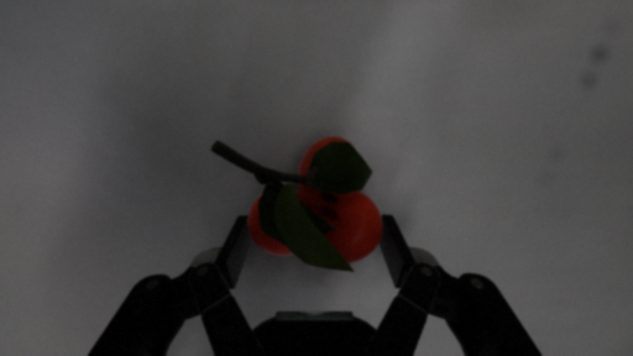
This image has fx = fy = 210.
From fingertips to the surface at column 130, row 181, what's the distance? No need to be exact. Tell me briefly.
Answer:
I'd put it at 0.14 m.
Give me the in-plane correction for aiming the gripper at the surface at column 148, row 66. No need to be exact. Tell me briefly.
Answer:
Move the gripper 0.12 m to the left and 0.09 m up.
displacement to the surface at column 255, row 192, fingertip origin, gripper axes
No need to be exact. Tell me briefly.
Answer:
You'd move 0.04 m to the left, 0.01 m up and 0.01 m forward.
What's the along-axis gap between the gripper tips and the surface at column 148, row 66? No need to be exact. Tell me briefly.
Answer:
It's 0.05 m.
